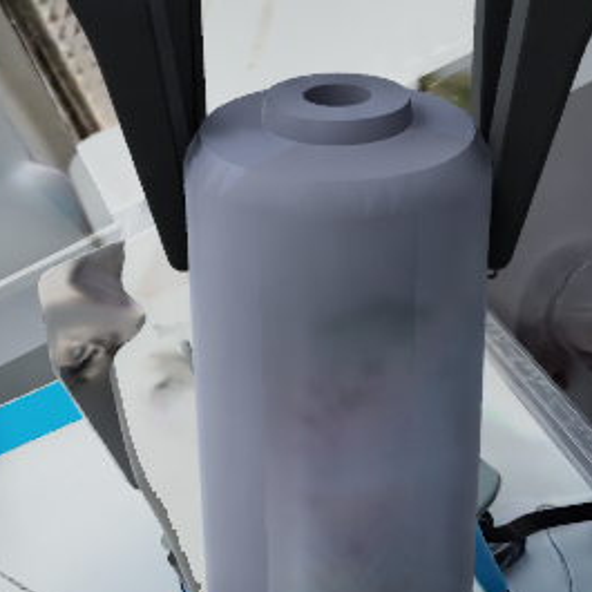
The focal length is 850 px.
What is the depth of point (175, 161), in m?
0.109
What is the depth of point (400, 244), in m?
0.101
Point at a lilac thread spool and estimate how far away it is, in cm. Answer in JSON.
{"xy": [300, 253], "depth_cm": 10.0}
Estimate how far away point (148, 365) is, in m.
0.395
